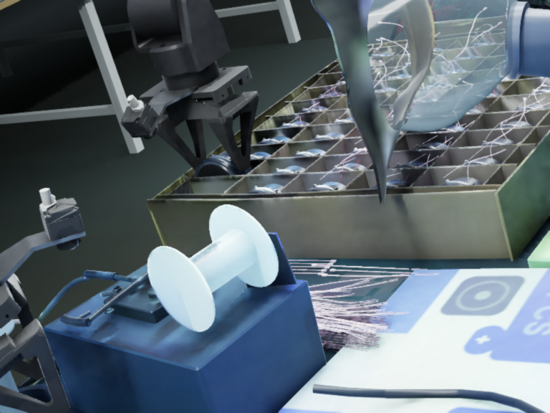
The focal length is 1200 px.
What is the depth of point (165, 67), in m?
1.19
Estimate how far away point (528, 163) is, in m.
1.05
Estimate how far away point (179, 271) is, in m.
0.85
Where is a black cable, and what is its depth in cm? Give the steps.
Position in the image: (369, 394)
Opposite edges: (313, 384), (529, 404)
Apparent size = sqrt((529 - 313)**2 + (404 - 384)**2) = 217 px
Physical size ~ 15.7 cm
Depth = focal length * physical size / apparent size = 1200 * 15.7 / 217 = 86.8 cm
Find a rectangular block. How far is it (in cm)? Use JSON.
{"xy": [129, 345], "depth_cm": 90.8}
